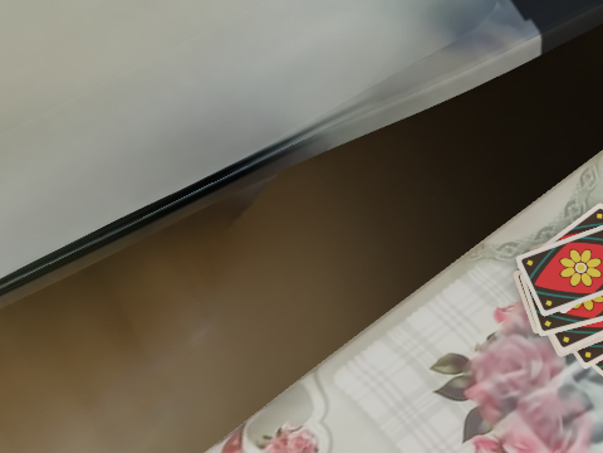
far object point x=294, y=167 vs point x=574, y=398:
Point x=294, y=167
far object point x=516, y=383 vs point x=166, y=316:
Point x=166, y=316
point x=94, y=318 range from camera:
2.62 metres
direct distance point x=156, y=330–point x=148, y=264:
0.09 metres
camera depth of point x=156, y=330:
2.61 metres
